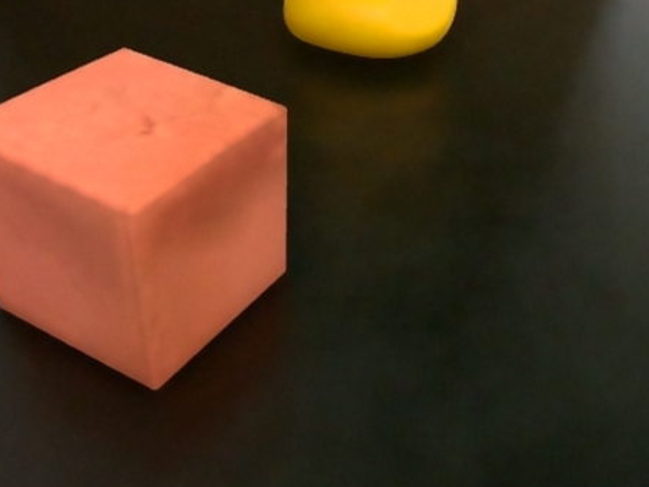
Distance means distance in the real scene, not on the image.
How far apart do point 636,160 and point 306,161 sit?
8.1cm

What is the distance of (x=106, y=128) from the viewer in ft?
0.384

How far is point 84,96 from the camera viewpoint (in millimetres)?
124

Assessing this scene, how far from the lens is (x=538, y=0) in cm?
26.4

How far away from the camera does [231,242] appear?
125 millimetres

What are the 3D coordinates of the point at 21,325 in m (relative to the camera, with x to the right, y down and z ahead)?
(-0.049, 0.013, 0.133)

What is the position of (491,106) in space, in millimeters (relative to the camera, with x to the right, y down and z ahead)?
(44, -36, 201)

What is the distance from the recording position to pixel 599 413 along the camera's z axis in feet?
0.398

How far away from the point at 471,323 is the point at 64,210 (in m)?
0.070

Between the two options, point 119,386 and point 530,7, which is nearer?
point 119,386

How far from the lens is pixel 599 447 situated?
0.116 metres

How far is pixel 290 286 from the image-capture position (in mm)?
143

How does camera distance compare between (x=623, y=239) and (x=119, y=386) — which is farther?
(x=623, y=239)

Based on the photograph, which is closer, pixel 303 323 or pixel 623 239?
pixel 303 323

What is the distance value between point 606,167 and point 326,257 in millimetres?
77

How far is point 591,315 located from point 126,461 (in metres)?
0.084

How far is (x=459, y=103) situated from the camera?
20.2 centimetres
